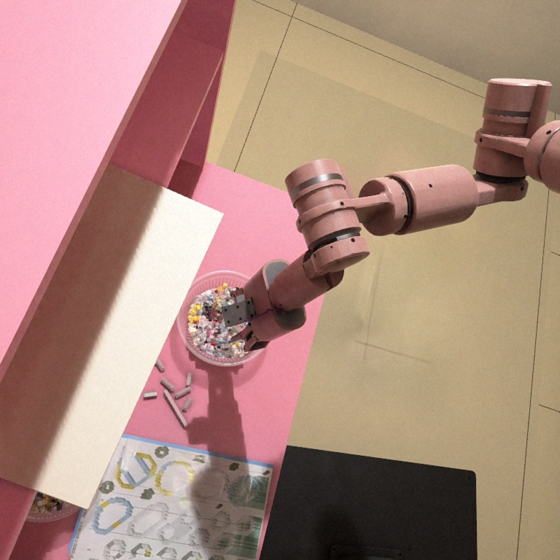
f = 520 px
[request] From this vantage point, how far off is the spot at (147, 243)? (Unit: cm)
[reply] 58.2
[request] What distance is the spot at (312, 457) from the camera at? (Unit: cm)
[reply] 122.5
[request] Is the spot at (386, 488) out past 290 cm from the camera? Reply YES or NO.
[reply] NO.
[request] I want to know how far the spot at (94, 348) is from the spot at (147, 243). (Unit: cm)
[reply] 12.8
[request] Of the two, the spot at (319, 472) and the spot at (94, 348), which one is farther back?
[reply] spot at (319, 472)
